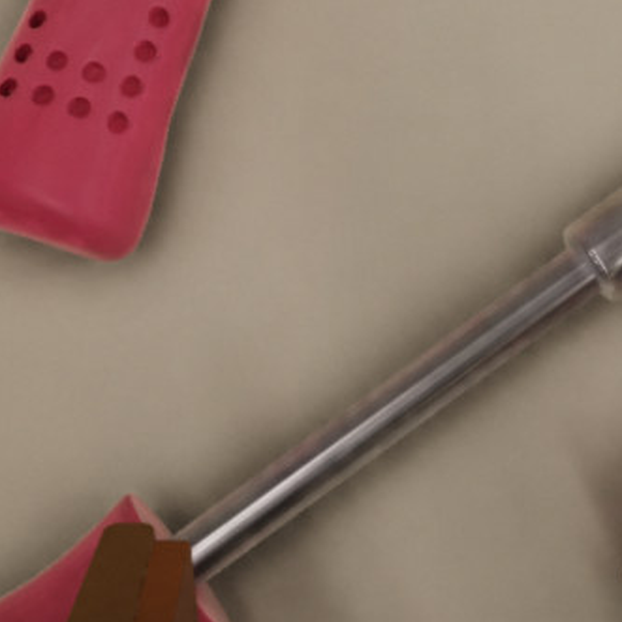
<question>What's the depth to the surface at x=262, y=299? I need it in centimetres.</question>
<answer>20.6 cm</answer>
<question>Depth to the surface at x=621, y=579, please. I need it in centimetres.</question>
<answer>19.0 cm</answer>
<question>Please report the distance between the lens and the surface at x=450, y=269. I need it in centimetres.</question>
<answer>20.2 cm</answer>
<question>Is the surface at x=12, y=211 less than 36 cm out from the lens? (yes/no)</question>
<answer>Yes</answer>
<question>dist the surface at x=12, y=211 to the surface at x=450, y=269? I need it in centimetres.</question>
<answer>5.1 cm</answer>
<question>Please compute the straight-line distance between the surface at x=311, y=117 and the surface at x=621, y=579. I need it in centimetres.</question>
<answer>6.7 cm</answer>
<question>Say how far the surface at x=262, y=299 is from the surface at x=158, y=198. I need it in centimetres.</question>
<answer>1.9 cm</answer>
<question>distance from camera to the surface at x=311, y=117? I need it in centimetres.</question>
<answer>20.9 cm</answer>
